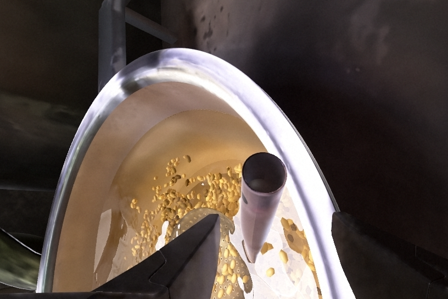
1. In the image seen by the wrist camera, must the arm shift upward or downward to aim at pixel (327, 297)?
It's down.
2. What's the distance from the claw tips to the metallic utensil?
It's 1 in.
3. What direction, left or right, puts the gripper in line with pixel (327, 297)?
Looks like right.
